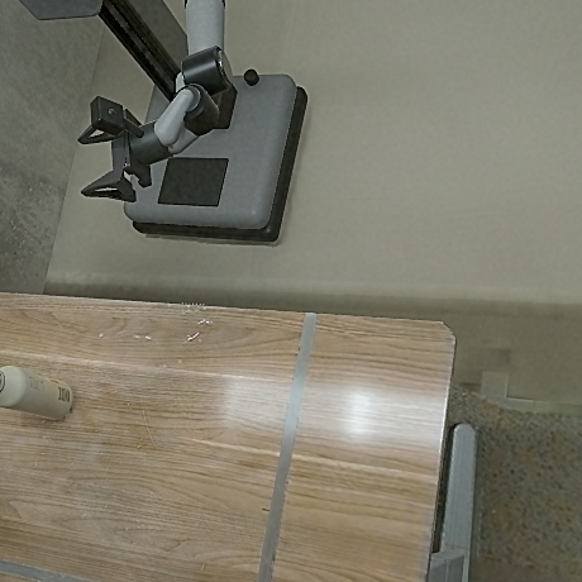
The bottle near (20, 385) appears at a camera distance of 3.4 feet.
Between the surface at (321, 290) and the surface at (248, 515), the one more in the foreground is the surface at (248, 515).
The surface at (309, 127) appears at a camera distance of 7.3 feet.
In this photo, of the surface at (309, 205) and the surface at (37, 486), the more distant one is the surface at (309, 205).
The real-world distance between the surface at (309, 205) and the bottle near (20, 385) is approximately 4.1 feet.
